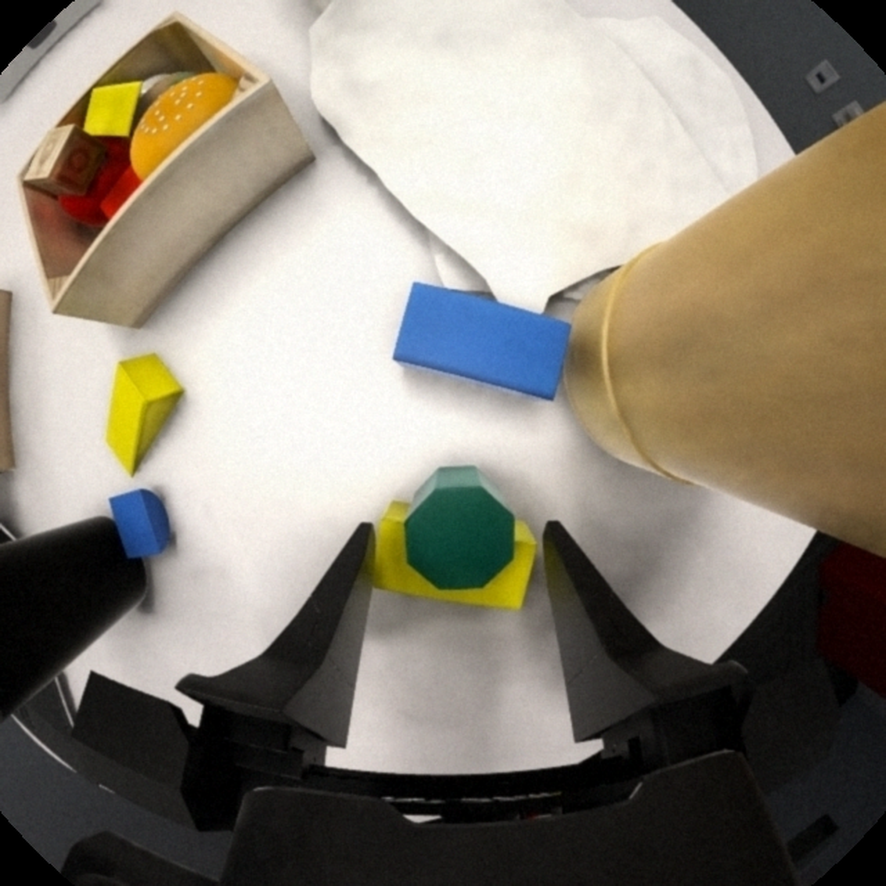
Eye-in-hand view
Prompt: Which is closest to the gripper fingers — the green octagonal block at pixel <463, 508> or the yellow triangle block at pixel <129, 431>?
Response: the green octagonal block

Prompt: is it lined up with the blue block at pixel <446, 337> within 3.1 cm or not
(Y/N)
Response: N

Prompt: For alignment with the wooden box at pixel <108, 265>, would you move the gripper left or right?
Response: left

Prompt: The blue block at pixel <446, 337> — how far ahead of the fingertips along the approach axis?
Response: 4.7 cm

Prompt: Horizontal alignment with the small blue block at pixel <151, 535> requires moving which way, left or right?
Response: left

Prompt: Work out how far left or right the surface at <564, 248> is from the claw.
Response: right: 4.2 cm

